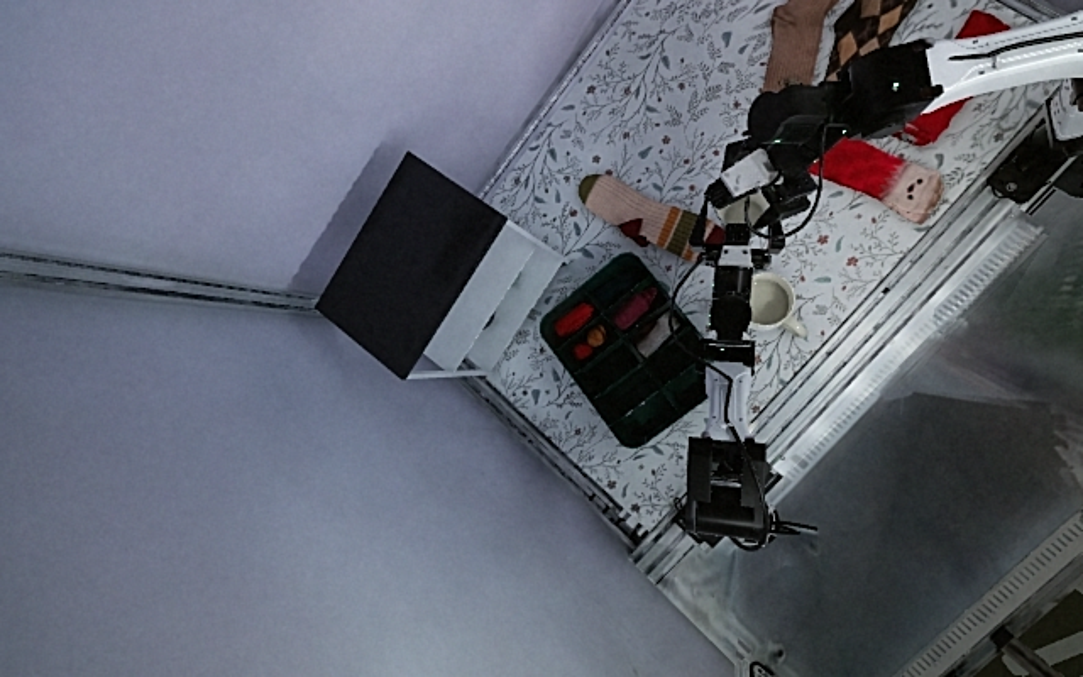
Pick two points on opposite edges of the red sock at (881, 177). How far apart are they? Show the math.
Physical span: about 8.0 cm
Endpoints: (872, 197), (892, 155)
Span in pixels = sqrt((892 - 872)^2 + (197 - 155)^2) = 47 px
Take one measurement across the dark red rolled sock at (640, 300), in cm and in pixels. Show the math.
Physical span: about 9.8 cm
Endpoints: (616, 324), (654, 287)
Span in pixels = sqrt((654 - 616)^2 + (324 - 287)^2) = 53 px
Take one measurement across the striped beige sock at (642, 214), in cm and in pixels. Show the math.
Physical span: about 8.9 cm
Endpoints: (632, 238), (649, 198)
Span in pixels = sqrt((649 - 632)^2 + (238 - 198)^2) = 43 px
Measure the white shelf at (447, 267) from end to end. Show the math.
Physical span: about 29.3 cm
Endpoints: (382, 365), (489, 205)
Span in pixels = sqrt((489 - 382)^2 + (365 - 205)^2) = 192 px
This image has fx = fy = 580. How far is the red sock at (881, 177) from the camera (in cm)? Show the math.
Distance from the camera = focal length * physical span / span in pixels = 580 * 8.0 / 47 = 98.7 cm
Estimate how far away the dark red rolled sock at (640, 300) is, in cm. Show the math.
Distance from the camera = focal length * physical span / span in pixels = 580 * 9.8 / 53 = 107.2 cm
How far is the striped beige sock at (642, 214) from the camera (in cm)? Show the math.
Distance from the camera = focal length * physical span / span in pixels = 580 * 8.9 / 43 = 120.0 cm
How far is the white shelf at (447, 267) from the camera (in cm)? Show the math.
Distance from the camera = focal length * physical span / span in pixels = 580 * 29.3 / 192 = 88.5 cm
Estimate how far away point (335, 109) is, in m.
0.831
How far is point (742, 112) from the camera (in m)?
1.098
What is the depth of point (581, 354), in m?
1.118
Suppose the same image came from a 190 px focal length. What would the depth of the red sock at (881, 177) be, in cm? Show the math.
Distance from the camera = focal length * physical span / span in pixels = 190 * 8.0 / 47 = 32.3 cm
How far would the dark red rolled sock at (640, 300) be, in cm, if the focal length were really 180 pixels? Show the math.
Distance from the camera = focal length * physical span / span in pixels = 180 * 9.8 / 53 = 33.3 cm
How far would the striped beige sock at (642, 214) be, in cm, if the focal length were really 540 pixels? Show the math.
Distance from the camera = focal length * physical span / span in pixels = 540 * 8.9 / 43 = 111.8 cm
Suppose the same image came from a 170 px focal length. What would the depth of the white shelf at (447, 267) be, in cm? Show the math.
Distance from the camera = focal length * physical span / span in pixels = 170 * 29.3 / 192 = 25.9 cm
